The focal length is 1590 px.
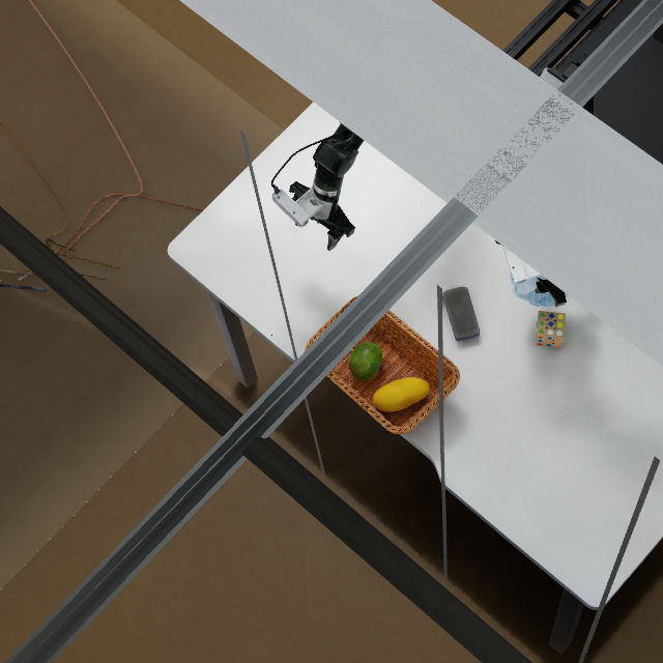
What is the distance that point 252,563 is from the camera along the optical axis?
394.5cm

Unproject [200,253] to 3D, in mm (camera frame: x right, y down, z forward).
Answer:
(-284, -170, 3450)

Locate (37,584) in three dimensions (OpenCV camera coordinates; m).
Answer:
(-0.731, 0.631, 3.962)

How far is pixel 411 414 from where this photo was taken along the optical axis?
3252 mm

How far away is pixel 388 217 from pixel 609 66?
223.5 centimetres

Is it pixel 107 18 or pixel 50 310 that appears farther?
pixel 107 18

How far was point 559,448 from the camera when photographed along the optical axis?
10.571ft

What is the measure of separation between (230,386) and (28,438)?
53.9cm

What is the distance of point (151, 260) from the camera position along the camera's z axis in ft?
14.077

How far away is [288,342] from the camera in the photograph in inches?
132.05

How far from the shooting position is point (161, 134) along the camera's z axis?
4.442 metres

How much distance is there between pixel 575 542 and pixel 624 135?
922 millimetres

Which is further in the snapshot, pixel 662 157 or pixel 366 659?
pixel 366 659

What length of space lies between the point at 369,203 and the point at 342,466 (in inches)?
32.94

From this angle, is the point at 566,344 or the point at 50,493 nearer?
the point at 566,344

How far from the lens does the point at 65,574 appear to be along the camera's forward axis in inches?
156.20

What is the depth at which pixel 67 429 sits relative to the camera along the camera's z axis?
4.118 metres
